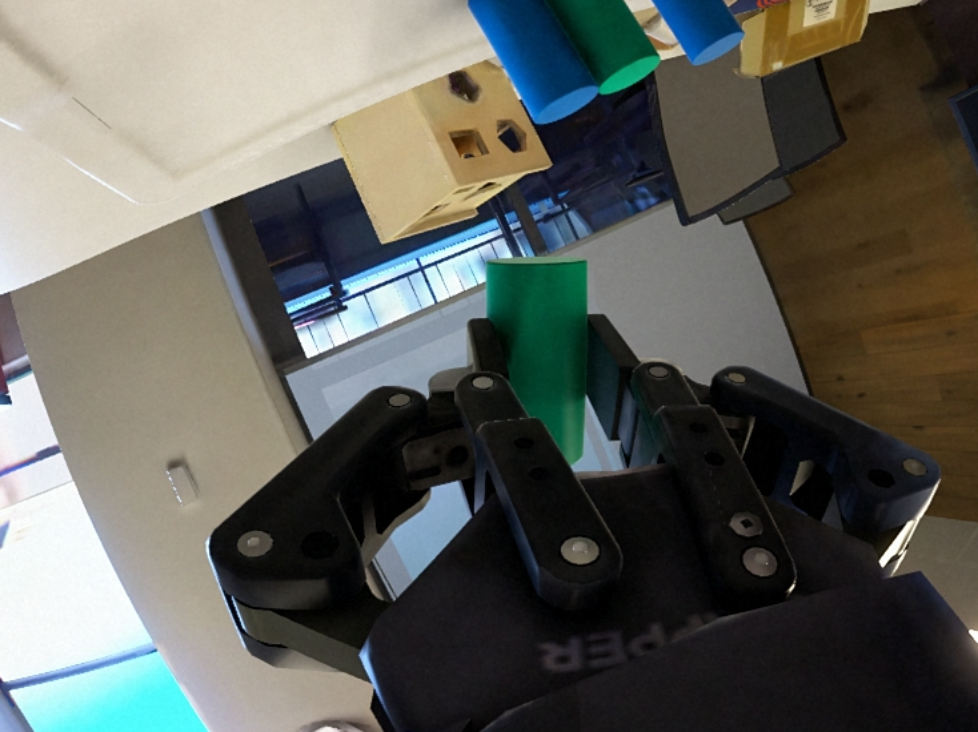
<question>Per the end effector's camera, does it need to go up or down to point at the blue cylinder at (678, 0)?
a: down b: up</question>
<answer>b</answer>
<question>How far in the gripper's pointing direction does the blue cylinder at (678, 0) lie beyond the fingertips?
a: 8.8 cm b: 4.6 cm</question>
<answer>a</answer>
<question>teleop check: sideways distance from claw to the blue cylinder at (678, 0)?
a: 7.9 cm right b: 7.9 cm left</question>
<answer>a</answer>
